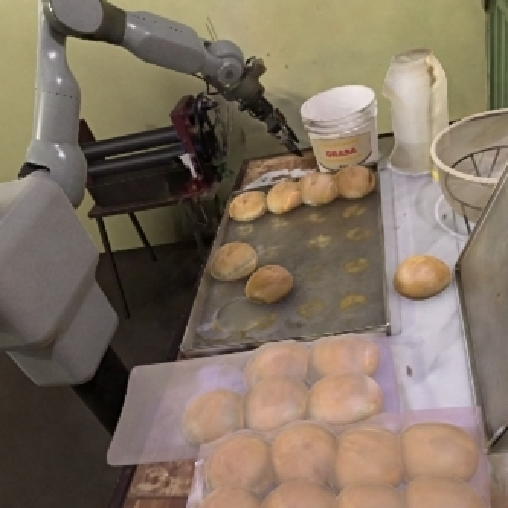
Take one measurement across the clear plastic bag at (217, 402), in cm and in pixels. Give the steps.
Real size ≈ 54.8 cm
Edge pixels: (119, 420), (394, 370)
Size in the image = √((394 - 119)² + (420 - 370)²) = 280 px
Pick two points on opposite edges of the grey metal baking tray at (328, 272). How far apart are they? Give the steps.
Real size ≈ 45.8 cm
Edge pixels: (204, 269), (385, 247)
Size in the image = √((385 - 204)² + (269 - 247)²) = 182 px
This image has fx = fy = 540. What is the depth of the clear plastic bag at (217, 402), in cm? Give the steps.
Distance = focal length · real size / size in the image = 540 · 54.8 / 280 = 105.7 cm
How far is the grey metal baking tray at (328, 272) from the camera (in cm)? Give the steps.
Distance = focal length · real size / size in the image = 540 · 45.8 / 182 = 135.9 cm
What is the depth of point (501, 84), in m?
2.279
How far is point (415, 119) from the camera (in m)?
1.361
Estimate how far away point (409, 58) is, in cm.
138.6
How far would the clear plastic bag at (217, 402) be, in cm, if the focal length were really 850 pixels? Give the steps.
Distance = focal length · real size / size in the image = 850 · 54.8 / 280 = 166.4 cm
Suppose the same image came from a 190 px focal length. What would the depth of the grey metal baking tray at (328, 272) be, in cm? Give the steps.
Distance = focal length · real size / size in the image = 190 · 45.8 / 182 = 47.8 cm
